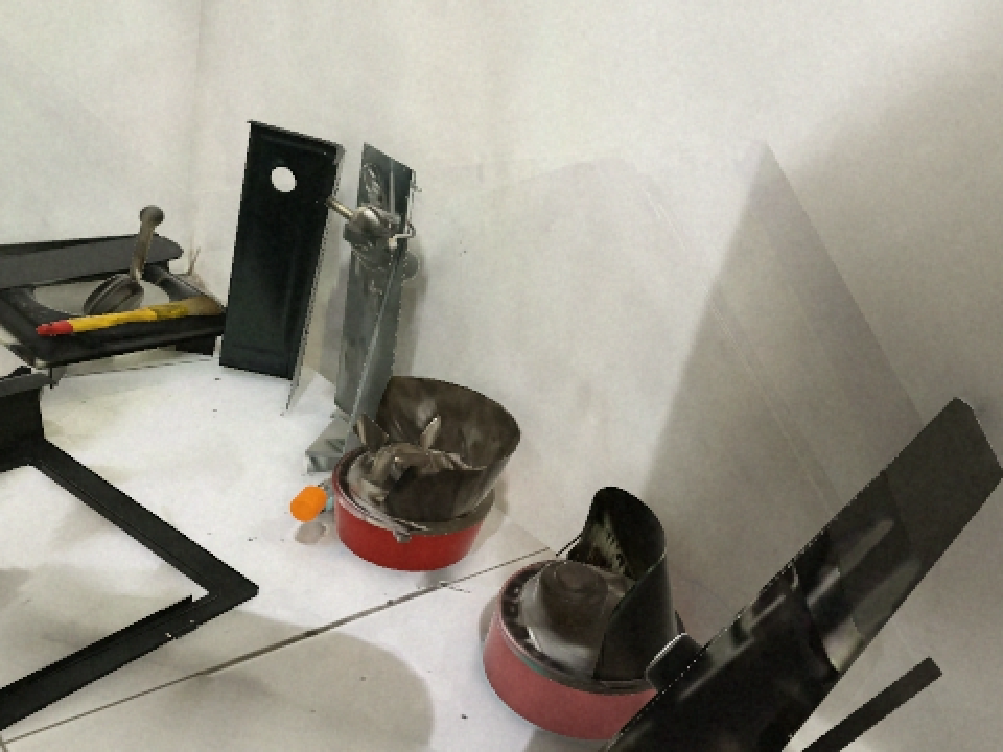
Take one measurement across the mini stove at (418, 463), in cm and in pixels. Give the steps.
Real size ≈ 16.7 cm
Opposite edges: (361, 557), (466, 386)
Size in the image = √((466 - 361)² + (557 - 386)²) = 201 px
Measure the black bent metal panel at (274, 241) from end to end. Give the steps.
Real size ≈ 24.2 cm
Opposite edges: (248, 371), (297, 131)
Size in the image = √((297 - 248)² + (371 - 131)²) = 245 px
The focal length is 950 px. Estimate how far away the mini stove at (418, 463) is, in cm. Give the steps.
Depth = focal length · real size / size in the image = 950 · 16.7 / 201 = 78.9 cm
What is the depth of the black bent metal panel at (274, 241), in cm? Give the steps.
Depth = focal length · real size / size in the image = 950 · 24.2 / 245 = 93.8 cm
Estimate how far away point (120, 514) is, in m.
0.709
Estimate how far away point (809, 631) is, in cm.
49.9
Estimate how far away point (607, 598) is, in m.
0.656
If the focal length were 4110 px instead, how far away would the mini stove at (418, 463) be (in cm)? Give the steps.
Depth = focal length · real size / size in the image = 4110 · 16.7 / 201 = 341.5 cm
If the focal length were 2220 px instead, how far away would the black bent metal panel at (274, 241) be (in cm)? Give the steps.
Depth = focal length · real size / size in the image = 2220 · 24.2 / 245 = 219.3 cm
